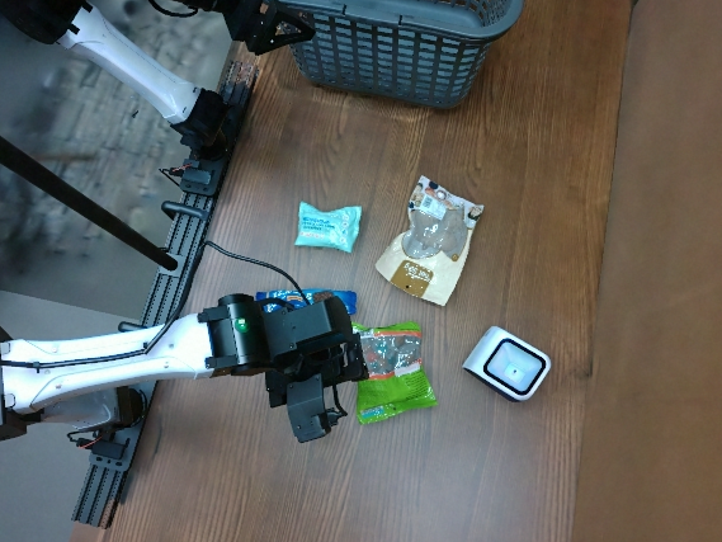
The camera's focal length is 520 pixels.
The straight-line distance between the white barcode scanner at pixel (505, 361) and the beige dried food bag at pixel (437, 260) is 8 in.
Between the gray plastic basket at pixel (388, 52) and the light teal packet at pixel (312, 226), the distance is 13 in.
From the viewpoint of this photo, the gray plastic basket at pixel (388, 52) is 35 in away.
The beige dried food bag at pixel (437, 260) has a depth from the camera of 37 in.
The depth of the spot at (0, 160) is 21 in.
The actual distance between the spot at (468, 207) and the spot at (607, 14) is close to 21 in.
